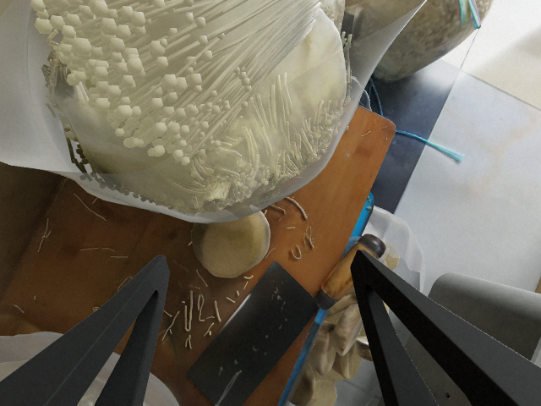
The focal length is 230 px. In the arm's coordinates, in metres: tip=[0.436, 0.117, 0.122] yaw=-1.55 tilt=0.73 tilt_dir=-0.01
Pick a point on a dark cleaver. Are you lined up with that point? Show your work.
Dark cleaver: at (289, 312)
Going straight down, the gripper lands at: (251, 237)
Error right in the image ≈ 0.047 m
Error up in the image ≈ -0.094 m
Image right, in the arm's axes = (cos(yaw), sin(yaw)) = (cos(-1.55), sin(-1.55)) = (0.021, -1.000)
Image up, in the arm's axes = (-sin(yaw), cos(yaw)) = (1.000, 0.021)
Move = error right * image right + error up * image up = 0.047 * (0.021, -1.000) + (-0.094) * (1.000, 0.021) = (-0.093, -0.049) m
New position = tip + move = (0.436, 0.117) + (-0.093, -0.049) = (0.343, 0.068) m
Distance to move = sqrt((-0.093)^2 + (-0.049)^2) = 0.105 m
Lined up (within 0.02 m)? 0.105 >= 0.02, so no
